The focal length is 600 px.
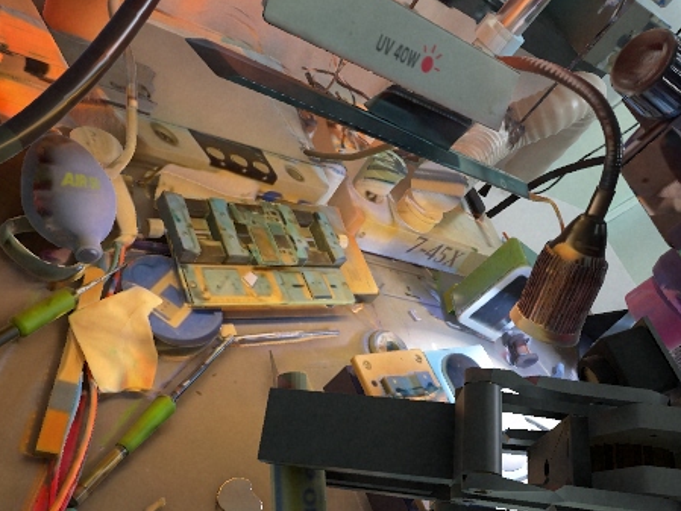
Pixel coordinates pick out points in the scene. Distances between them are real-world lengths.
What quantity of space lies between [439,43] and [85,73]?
217 millimetres

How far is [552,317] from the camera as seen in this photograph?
1.277ft

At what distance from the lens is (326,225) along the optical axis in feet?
1.752

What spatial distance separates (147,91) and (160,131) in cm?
4.9

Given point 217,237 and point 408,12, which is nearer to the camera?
point 408,12

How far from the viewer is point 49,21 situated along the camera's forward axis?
49.0 cm

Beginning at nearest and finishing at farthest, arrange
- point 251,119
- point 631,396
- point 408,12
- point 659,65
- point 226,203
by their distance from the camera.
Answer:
point 631,396 → point 408,12 → point 659,65 → point 226,203 → point 251,119

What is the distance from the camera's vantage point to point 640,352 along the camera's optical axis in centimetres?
20.2

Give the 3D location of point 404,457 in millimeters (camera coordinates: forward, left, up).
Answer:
(175, -19, -60)

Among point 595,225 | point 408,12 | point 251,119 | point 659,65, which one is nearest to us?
point 408,12

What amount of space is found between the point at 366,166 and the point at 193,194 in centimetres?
17.0

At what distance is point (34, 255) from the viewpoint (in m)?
0.375

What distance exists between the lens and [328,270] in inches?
20.20

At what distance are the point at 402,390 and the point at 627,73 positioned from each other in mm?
278

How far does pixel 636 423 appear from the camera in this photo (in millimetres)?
160

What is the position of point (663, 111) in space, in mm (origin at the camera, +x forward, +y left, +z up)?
(433, -232, 103)

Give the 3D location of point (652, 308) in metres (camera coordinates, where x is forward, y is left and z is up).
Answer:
(0.411, -0.216, -0.037)

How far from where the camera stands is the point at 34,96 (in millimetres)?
430

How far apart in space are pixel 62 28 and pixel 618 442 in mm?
499

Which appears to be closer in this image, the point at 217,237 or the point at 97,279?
the point at 97,279

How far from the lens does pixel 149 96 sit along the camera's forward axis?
19.82 inches

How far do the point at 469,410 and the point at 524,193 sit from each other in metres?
0.365

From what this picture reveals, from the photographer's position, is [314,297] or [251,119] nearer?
[314,297]
